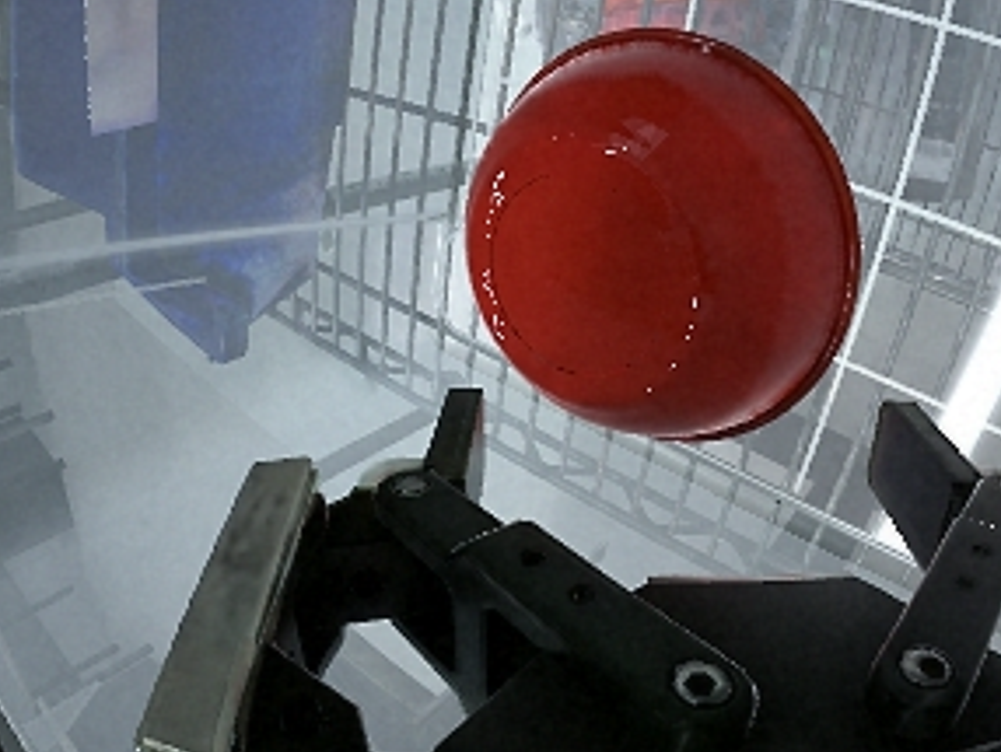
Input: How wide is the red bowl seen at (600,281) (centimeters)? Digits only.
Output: 13.3
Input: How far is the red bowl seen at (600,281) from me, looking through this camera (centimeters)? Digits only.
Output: 23.8
